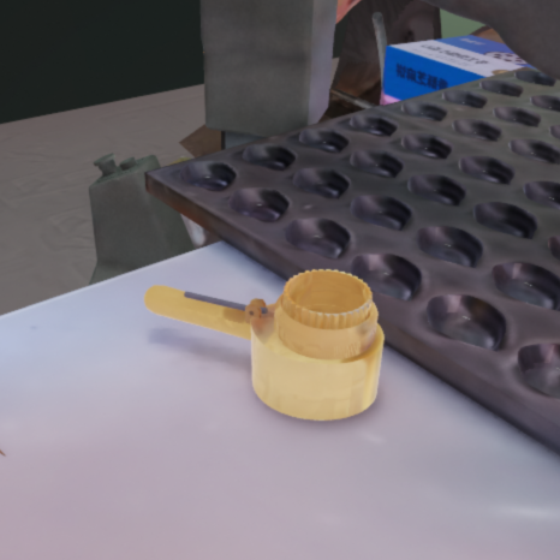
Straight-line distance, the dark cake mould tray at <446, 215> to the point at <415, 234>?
0.063m
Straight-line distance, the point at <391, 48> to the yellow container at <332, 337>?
1.495m
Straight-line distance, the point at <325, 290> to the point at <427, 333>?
0.105m
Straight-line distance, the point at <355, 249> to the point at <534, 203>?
0.249m
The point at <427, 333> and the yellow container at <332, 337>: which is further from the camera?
the point at <427, 333>
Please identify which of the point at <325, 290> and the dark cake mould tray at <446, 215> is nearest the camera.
the point at <325, 290>
